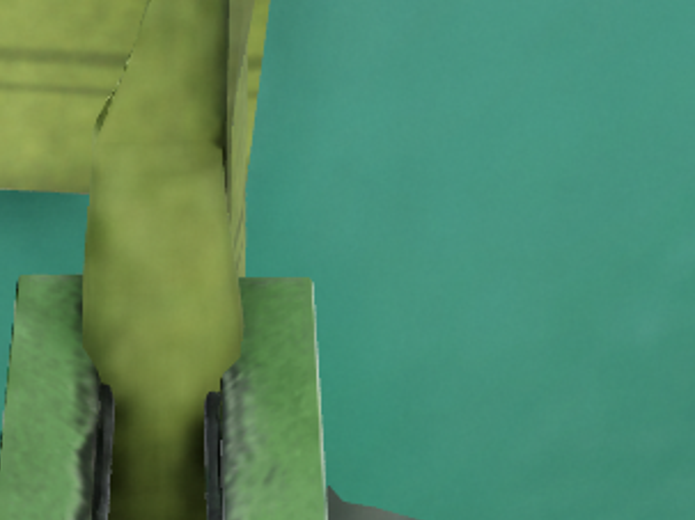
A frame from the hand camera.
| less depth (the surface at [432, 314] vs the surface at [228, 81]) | the surface at [228, 81] |
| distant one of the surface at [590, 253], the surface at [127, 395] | the surface at [590, 253] |
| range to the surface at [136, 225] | 14.3 centimetres |
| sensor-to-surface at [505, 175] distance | 28.4 centimetres |
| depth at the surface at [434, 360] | 29.6 centimetres |
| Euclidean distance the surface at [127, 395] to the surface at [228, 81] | 2.5 centimetres |
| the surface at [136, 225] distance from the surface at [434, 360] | 15.7 centimetres |
